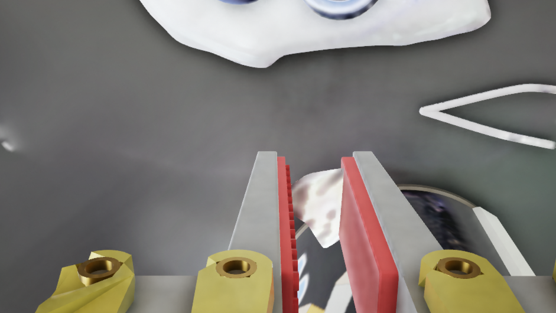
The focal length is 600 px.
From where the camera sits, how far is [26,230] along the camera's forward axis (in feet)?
0.783

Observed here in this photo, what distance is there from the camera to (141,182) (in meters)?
0.230

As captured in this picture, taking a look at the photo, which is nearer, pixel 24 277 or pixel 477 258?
pixel 477 258

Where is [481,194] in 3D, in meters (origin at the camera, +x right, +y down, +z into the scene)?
(0.078, 0.015, 0.231)

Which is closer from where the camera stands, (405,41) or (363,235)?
(363,235)

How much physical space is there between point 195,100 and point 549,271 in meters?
0.158

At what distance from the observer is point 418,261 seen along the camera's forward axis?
0.097 metres

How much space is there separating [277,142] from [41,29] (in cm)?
9.2

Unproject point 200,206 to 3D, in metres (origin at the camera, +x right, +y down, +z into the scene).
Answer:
(-0.030, 0.020, 0.234)

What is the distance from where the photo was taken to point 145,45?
0.208 meters

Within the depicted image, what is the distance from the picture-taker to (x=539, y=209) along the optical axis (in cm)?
23.3

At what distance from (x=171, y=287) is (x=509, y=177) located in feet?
0.569

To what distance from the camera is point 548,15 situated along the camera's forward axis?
20.3 centimetres

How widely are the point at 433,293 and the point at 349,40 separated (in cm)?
12.3

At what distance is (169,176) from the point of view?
0.228m

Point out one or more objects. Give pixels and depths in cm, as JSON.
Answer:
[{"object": "blue handled scissors", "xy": [338, 9], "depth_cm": 16.6}, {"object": "white paper scrap", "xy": [325, 197], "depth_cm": 14.7}]

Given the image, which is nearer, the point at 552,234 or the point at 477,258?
the point at 477,258

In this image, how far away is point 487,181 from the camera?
0.749 feet
